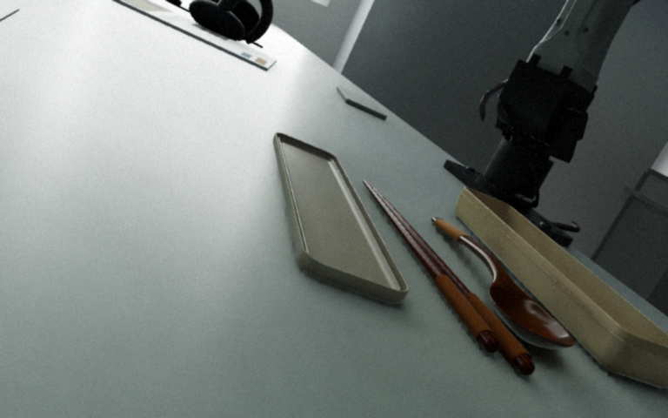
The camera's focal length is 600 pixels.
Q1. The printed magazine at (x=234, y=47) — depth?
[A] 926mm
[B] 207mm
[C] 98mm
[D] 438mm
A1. A

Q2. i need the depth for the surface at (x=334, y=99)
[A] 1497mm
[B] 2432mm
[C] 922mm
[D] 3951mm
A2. C

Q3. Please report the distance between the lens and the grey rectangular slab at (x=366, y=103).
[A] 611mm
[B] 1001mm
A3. B

